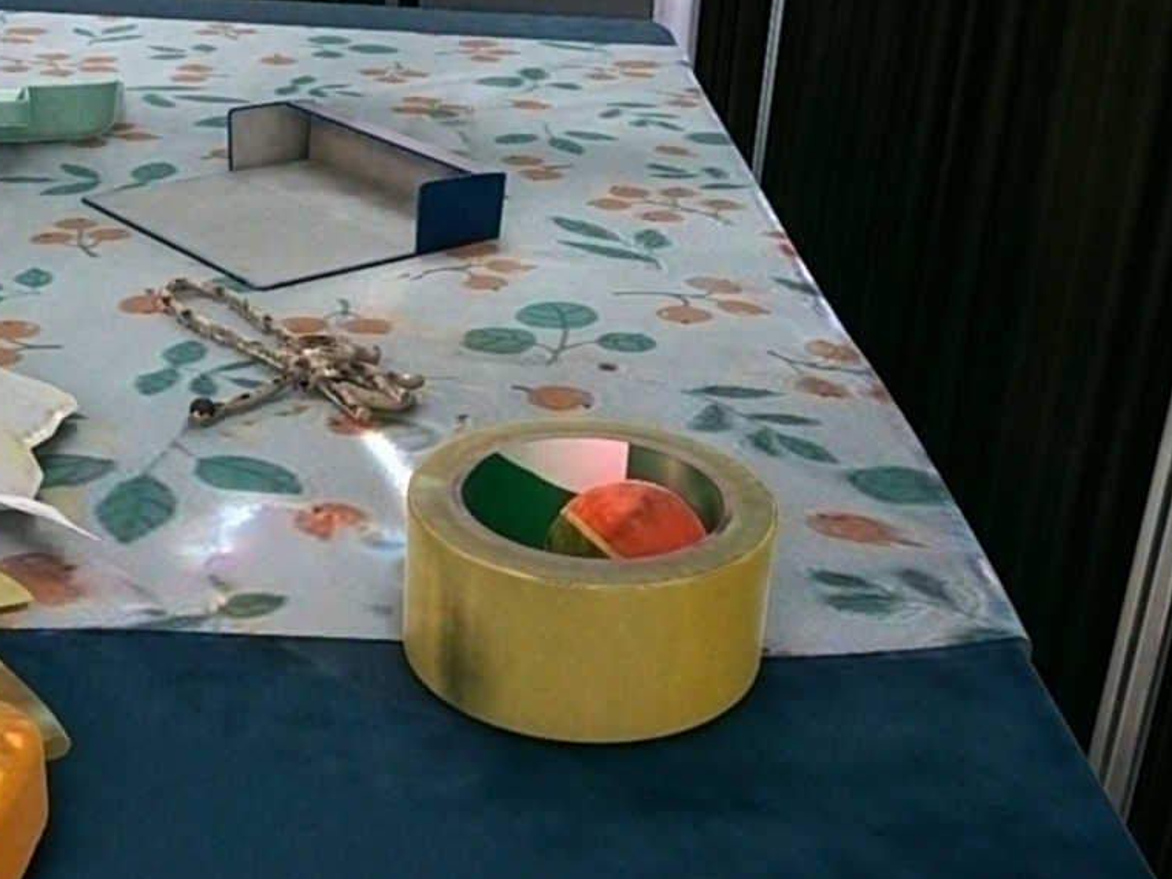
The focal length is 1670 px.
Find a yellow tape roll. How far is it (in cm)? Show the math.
Location: (544, 621)
Opposite edges: (405, 570), (768, 590)
Span in pixels = √((768 - 405)² + (590 - 570)²) = 364 px
Physical span ≈ 9.8 cm
Distance from the camera = focal length × physical span / span in pixels = 1670 × 9.8 / 364 = 45.0 cm
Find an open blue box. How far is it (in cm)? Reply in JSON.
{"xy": [348, 188], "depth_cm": 87.4}
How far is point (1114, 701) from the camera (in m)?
1.02
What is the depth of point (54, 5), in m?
1.27
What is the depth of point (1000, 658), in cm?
49.5
